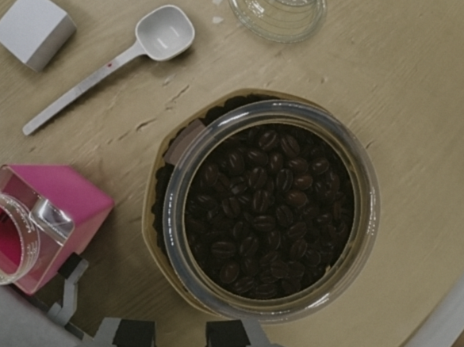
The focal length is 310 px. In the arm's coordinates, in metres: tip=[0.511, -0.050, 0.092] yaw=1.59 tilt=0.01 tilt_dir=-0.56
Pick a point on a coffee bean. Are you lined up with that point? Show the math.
Coffee bean: at (235, 168)
Where the gripper would land: (181, 280)
Gap right in the image ~ 0.021 m
Gap up in the image ~ 0.052 m
Image right, in the arm's axes = (cos(yaw), sin(yaw)) = (cos(1.59), sin(1.59)) = (-0.019, 1.000)
Image up, in the arm's axes = (-sin(yaw), cos(yaw)) = (-1.000, -0.019)
Move = gap right * image right + gap up * image up = 0.021 * (-0.019, 1.000) + 0.052 * (-1.000, -0.019) = (-0.052, 0.020) m
Goal = tip + move = (0.511, -0.050) + (-0.052, 0.020) = (0.459, -0.030) m
Distance to move = sqrt((-0.052)**2 + 0.020**2) = 0.056 m
Lined up (within 0.02 m)? 0.056 >= 0.02, so no
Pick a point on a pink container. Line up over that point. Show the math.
Pink container: at (67, 220)
Where the gripper would land: (181, 280)
Gap right in the image ~ -0.060 m
Gap up in the image ~ 0.022 m
Image right, in the arm's axes = (cos(yaw), sin(yaw)) = (cos(1.59), sin(1.59)) = (-0.019, 1.000)
Image up, in the arm's axes = (-sin(yaw), cos(yaw)) = (-1.000, -0.019)
Move = gap right * image right + gap up * image up = -0.060 * (-0.019, 1.000) + 0.022 * (-1.000, -0.019) = (-0.021, -0.060) m
Goal = tip + move = (0.511, -0.050) + (-0.021, -0.060) = (0.490, -0.110) m
Distance to move = sqrt((-0.021)**2 + (-0.060)**2) = 0.064 m
Lined up to begin with (within 0.02 m)? 0.064 >= 0.02, so no
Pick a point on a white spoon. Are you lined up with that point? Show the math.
White spoon: at (163, 24)
Where the gripper would land: (181, 280)
Gap right in the image ~ -0.020 m
Gap up in the image ~ 0.173 m
Image right, in the arm's axes = (cos(yaw), sin(yaw)) = (cos(1.59), sin(1.59)) = (-0.019, 1.000)
Image up, in the arm's axes = (-sin(yaw), cos(yaw)) = (-1.000, -0.019)
Move = gap right * image right + gap up * image up = -0.020 * (-0.019, 1.000) + 0.173 * (-1.000, -0.019) = (-0.173, -0.023) m
Goal = tip + move = (0.511, -0.050) + (-0.173, -0.023) = (0.338, -0.073) m
Distance to move = sqrt((-0.173)**2 + (-0.023)**2) = 0.175 m
Lined up (within 0.02 m)? 0.175 >= 0.02, so no
